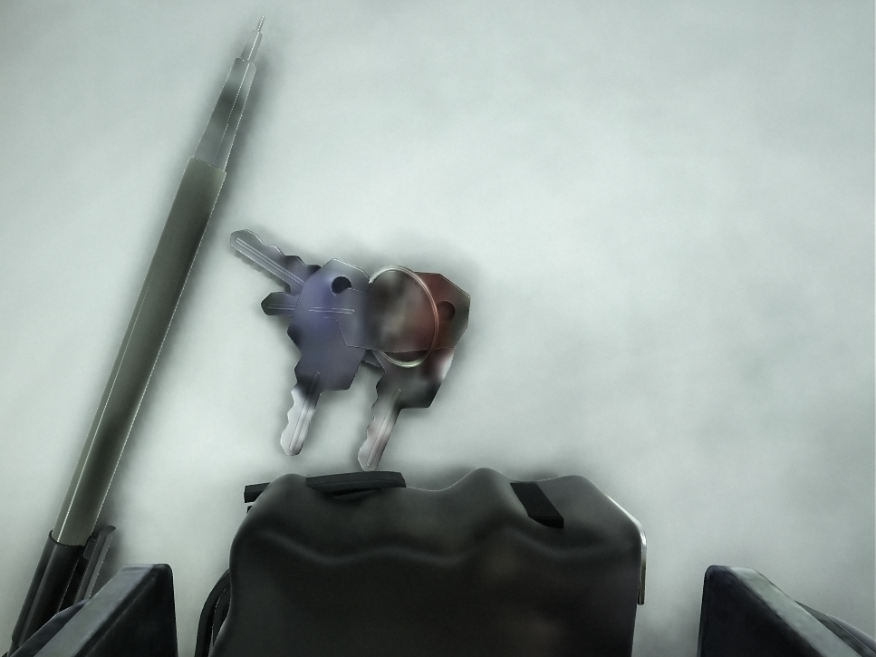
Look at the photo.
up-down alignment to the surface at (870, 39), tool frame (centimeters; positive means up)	10
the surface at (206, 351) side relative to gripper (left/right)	left
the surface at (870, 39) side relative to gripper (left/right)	right
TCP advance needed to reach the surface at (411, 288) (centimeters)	1
